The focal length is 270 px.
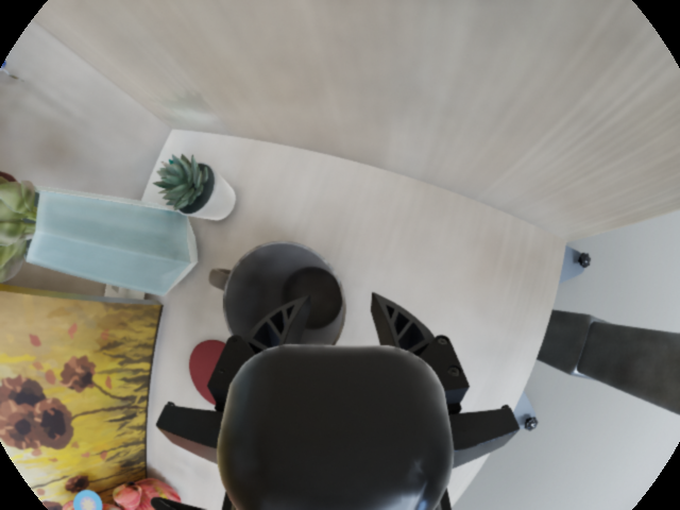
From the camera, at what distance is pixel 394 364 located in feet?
0.107

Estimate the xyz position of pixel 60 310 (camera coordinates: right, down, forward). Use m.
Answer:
(-0.280, 0.056, 0.157)

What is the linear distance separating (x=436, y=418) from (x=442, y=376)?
0.264ft

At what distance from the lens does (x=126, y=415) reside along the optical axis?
24.6cm

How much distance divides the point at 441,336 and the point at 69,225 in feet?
0.829

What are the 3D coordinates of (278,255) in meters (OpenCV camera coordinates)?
(-0.047, 0.000, 0.204)

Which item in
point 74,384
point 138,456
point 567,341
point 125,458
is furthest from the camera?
point 567,341

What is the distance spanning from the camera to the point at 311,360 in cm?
3.4

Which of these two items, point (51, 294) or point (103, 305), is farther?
point (103, 305)

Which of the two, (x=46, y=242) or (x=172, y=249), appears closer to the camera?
(x=46, y=242)

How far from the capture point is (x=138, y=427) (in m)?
0.266

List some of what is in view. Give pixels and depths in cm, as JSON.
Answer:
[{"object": "light blue vase", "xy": [164, 252], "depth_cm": 21.8}, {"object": "small potted succulent", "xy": [193, 199], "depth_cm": 22.9}]

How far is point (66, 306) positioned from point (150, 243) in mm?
125

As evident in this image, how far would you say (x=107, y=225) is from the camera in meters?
0.160

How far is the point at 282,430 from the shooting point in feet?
0.072

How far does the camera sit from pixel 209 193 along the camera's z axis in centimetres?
23.9

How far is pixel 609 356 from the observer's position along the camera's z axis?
0.250 metres

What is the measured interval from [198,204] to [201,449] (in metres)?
0.225
